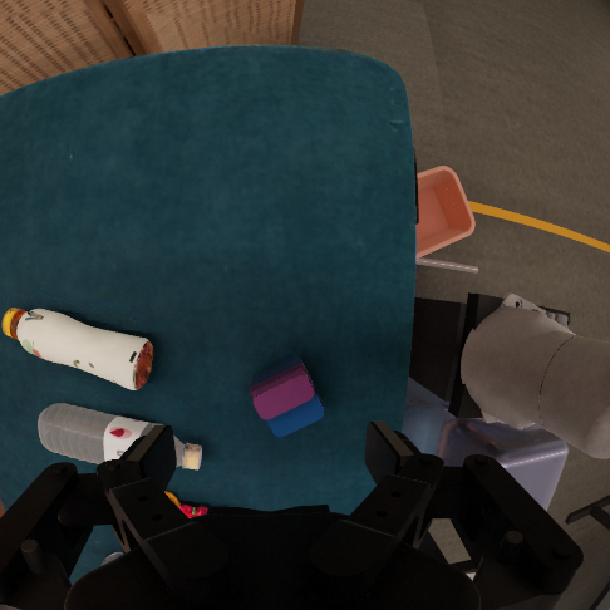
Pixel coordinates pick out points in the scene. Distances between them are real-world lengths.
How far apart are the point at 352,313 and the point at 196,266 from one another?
0.197m

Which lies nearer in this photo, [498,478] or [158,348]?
[498,478]

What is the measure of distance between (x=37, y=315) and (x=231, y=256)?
0.256 m

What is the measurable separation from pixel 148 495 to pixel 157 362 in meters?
0.355

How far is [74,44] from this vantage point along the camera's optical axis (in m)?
0.426

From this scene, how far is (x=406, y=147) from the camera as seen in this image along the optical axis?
407mm

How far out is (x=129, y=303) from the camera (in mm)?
380

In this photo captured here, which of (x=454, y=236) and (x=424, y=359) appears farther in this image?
(x=454, y=236)

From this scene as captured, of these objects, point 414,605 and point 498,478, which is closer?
point 414,605

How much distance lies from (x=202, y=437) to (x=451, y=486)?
0.379m

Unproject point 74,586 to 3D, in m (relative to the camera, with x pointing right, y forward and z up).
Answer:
(-0.044, 0.037, -0.053)

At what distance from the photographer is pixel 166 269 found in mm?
383

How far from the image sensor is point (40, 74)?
451 mm

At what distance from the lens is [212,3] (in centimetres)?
53.5

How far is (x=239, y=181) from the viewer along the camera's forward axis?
1.267 ft

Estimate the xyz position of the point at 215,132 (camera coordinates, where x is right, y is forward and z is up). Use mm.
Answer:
(-109, 378, 221)

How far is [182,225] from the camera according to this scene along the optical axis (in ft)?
1.253
